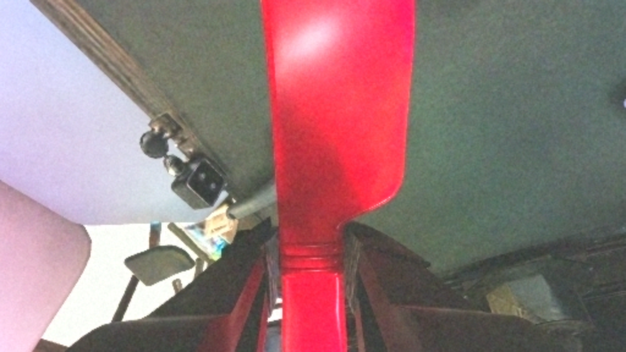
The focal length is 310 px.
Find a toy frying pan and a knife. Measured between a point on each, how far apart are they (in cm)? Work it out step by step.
Toy frying pan: pixel (256, 198), depth: about 36.7 cm
Knife: pixel (334, 113), depth: about 8.8 cm
Difference in the image plane: about 8.7 cm
Depth difference = 36.7 - 8.8 = 27.9 cm
Distance = sqrt(difference in the image plane^2 + depth difference^2) = sqrt(8.7^2 + 27.9^2) = 29.2 cm
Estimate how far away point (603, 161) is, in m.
0.378
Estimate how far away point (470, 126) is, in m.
0.339
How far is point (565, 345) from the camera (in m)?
0.457
